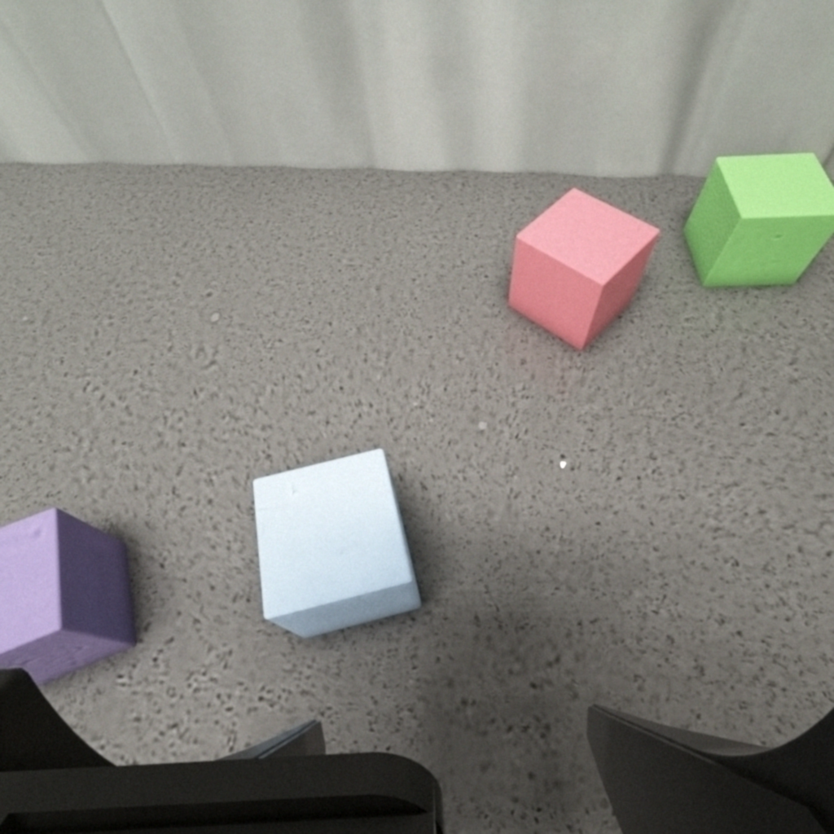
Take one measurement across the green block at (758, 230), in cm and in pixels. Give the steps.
Real span ≈ 7.4 cm
Endpoints: (757, 155), (760, 285)
Apparent span = √((760 − 757)² + (285 − 155)²) = 130 px
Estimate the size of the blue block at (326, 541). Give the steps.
Real span ≈ 7.2 cm
Endpoints: (308, 466), (347, 626)
Apparent span = √((347 − 308)² + (626 − 466)²) = 165 px
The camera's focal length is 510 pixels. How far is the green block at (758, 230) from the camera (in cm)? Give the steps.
Depth = focal length × real span / apparent span = 510 × 7.4 / 130 = 29.0 cm
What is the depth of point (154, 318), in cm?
33.8
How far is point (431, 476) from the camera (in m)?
0.268
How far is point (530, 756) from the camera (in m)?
0.204
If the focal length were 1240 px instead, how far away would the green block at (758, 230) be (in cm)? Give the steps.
Depth = focal length × real span / apparent span = 1240 × 7.4 / 130 = 70.6 cm
